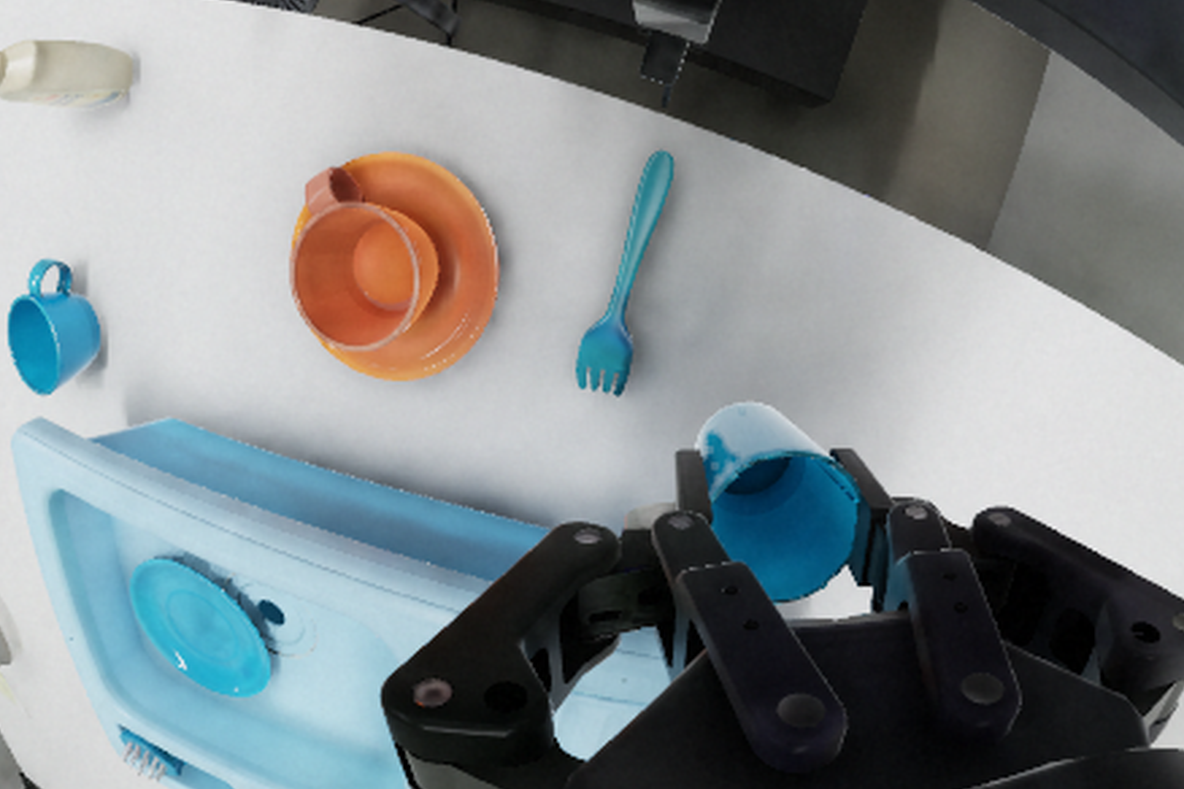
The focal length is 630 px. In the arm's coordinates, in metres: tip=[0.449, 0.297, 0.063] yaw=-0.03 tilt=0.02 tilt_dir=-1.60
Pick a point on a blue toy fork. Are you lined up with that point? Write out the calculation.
Blue toy fork: pixel (609, 358)
Spot straight below the gripper: (751, 448)
Error right in the image ≈ -0.047 m
Error up in the image ≈ 0.005 m
Image right, in the arm's axes = (cos(yaw), sin(yaw)) = (cos(-0.03), sin(-0.03)) = (1.000, -0.030)
Image up, in the arm's axes = (-sin(yaw), cos(yaw)) = (0.030, 1.000)
Move = error right · image right + error up · image up = -0.047 · (1.000, -0.030) + 0.005 · (0.030, 1.000) = (-0.047, 0.006) m
Goal = tip + move = (0.449, 0.297) + (-0.047, 0.006) = (0.402, 0.303) m
Distance to move = √((-0.047)² + 0.006²) = 0.047 m
Lined up (within 0.02 m)? 0.047 ≥ 0.02, so no
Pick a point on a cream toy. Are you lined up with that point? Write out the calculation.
Cream toy: pixel (71, 77)
Spot straight below the gripper: (751, 448)
Error right in the image ≈ -0.306 m
Error up in the image ≈ 0.152 m
Image right, in the arm's axes = (cos(yaw), sin(yaw)) = (cos(-0.03), sin(-0.03)) = (1.000, -0.030)
Image up, in the arm's axes = (-sin(yaw), cos(yaw)) = (0.030, 1.000)
Move = error right · image right + error up · image up = -0.306 · (1.000, -0.030) + 0.152 · (0.030, 1.000) = (-0.301, 0.161) m
Goal = tip + move = (0.449, 0.297) + (-0.301, 0.161) = (0.148, 0.458) m
Distance to move = √((-0.301)² + 0.161²) = 0.341 m
Lined up (within 0.02 m)? 0.341 ≥ 0.02, so no
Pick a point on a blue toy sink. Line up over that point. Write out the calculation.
Blue toy sink: pixel (93, 522)
Spot straight below the gripper: (751, 448)
Error right in the image ≈ -0.318 m
Error up in the image ≈ -0.072 m
Image right, in the arm's axes = (cos(yaw), sin(yaw)) = (cos(-0.03), sin(-0.03)) = (1.000, -0.030)
Image up, in the arm's axes = (-sin(yaw), cos(yaw)) = (0.030, 1.000)
Move = error right · image right + error up · image up = -0.318 · (1.000, -0.030) + (-0.072) · (0.030, 1.000) = (-0.320, -0.062) m
Goal = tip + move = (0.449, 0.297) + (-0.320, -0.062) = (0.129, 0.235) m
Distance to move = √((-0.320)² + (-0.062)²) = 0.326 m
Lined up to begin with (within 0.02 m)? 0.326 ≥ 0.02, so no
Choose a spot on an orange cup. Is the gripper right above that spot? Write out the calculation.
Orange cup: pixel (347, 314)
Spot straight below the gripper: (751, 448)
Error right in the image ≈ -0.159 m
Error up in the image ≈ 0.027 m
Image right, in the arm's axes = (cos(yaw), sin(yaw)) = (cos(-0.03), sin(-0.03)) = (1.000, -0.030)
Image up, in the arm's axes = (-sin(yaw), cos(yaw)) = (0.030, 1.000)
Move = error right · image right + error up · image up = -0.159 · (1.000, -0.030) + 0.027 · (0.030, 1.000) = (-0.158, 0.032) m
Goal = tip + move = (0.449, 0.297) + (-0.158, 0.032) = (0.291, 0.329) m
Distance to move = √((-0.158)² + 0.032²) = 0.161 m
Lined up (within 0.02 m)? 0.161 ≥ 0.02, so no
